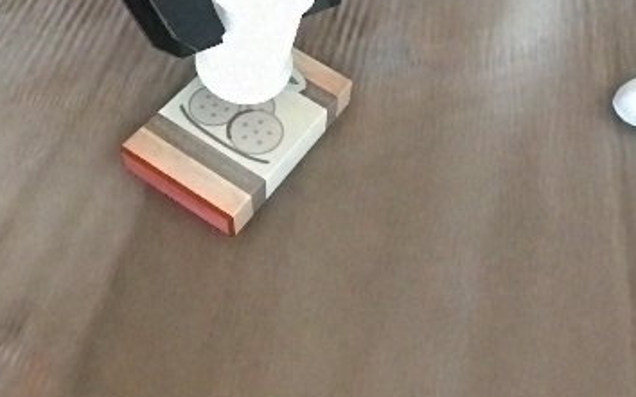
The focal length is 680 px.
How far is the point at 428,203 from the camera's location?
0.26m

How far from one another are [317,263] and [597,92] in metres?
0.15

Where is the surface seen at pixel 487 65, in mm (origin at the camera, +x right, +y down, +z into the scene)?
(75, -58, 291)

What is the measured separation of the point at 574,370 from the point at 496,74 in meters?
0.13

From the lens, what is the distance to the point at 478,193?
261mm

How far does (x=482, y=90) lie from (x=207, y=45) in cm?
14.6

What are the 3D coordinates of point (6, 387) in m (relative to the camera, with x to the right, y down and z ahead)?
(-0.089, 0.054, 0.227)

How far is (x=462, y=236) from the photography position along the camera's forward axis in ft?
0.83

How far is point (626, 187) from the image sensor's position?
0.868 feet

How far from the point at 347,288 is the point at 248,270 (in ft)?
0.11

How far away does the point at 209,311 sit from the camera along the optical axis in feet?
0.78

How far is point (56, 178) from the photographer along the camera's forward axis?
25.9cm

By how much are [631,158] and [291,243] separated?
0.472 feet

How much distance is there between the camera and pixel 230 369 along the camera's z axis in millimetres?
230

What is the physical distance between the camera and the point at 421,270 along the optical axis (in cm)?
24.6

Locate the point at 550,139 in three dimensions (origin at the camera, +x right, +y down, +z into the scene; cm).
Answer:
(9.7, -2.4, 27.4)

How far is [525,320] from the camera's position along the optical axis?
0.24m
